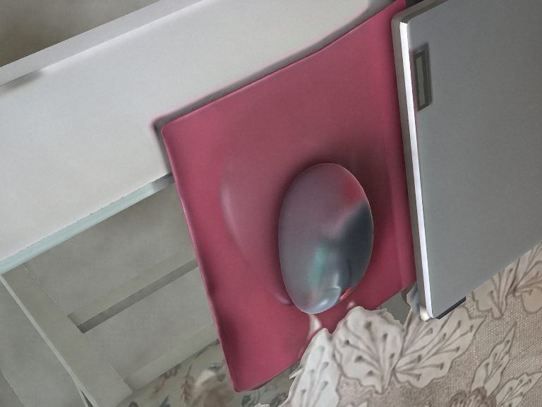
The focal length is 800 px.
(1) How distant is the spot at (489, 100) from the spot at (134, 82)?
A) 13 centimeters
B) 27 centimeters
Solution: B
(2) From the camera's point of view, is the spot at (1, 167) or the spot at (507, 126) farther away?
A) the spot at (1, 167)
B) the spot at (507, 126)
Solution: B
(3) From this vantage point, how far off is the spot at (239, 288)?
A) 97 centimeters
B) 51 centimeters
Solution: B
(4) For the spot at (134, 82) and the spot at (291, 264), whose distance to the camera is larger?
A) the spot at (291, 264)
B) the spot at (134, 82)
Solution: A
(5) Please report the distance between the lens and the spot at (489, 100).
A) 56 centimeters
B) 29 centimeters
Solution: A
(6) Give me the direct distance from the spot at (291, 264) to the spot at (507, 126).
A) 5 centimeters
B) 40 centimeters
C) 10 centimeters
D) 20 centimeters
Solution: D
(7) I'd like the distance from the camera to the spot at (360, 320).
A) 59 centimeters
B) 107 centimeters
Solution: A
